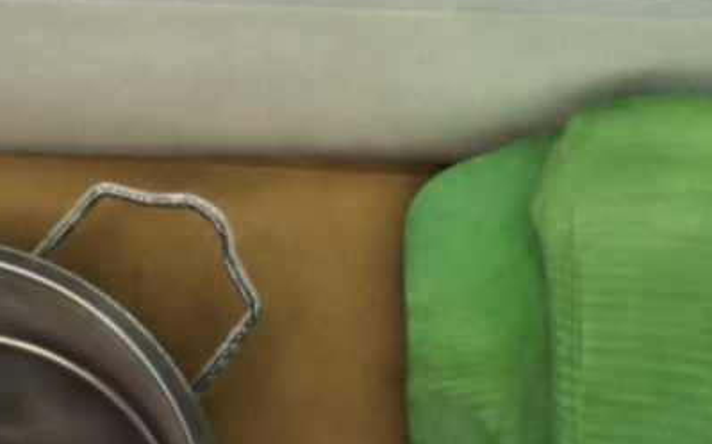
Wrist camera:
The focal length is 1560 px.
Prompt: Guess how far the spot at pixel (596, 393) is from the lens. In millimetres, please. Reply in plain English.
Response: The estimated depth of the spot at pixel (596, 393) from the camera is 231mm.

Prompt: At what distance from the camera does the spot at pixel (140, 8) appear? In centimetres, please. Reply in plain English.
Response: The distance between the lens and the spot at pixel (140, 8) is 21.0cm.

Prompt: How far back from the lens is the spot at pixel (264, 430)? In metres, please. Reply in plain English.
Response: From the lens, the spot at pixel (264, 430) is about 0.267m away.

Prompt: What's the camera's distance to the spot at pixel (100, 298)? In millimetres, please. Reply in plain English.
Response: In camera coordinates, the spot at pixel (100, 298) has a depth of 241mm.

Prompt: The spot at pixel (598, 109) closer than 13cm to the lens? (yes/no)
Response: No

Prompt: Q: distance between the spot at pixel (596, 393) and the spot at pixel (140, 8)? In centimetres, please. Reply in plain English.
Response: The spot at pixel (140, 8) lies at a distance from the spot at pixel (596, 393) of about 8.7cm.

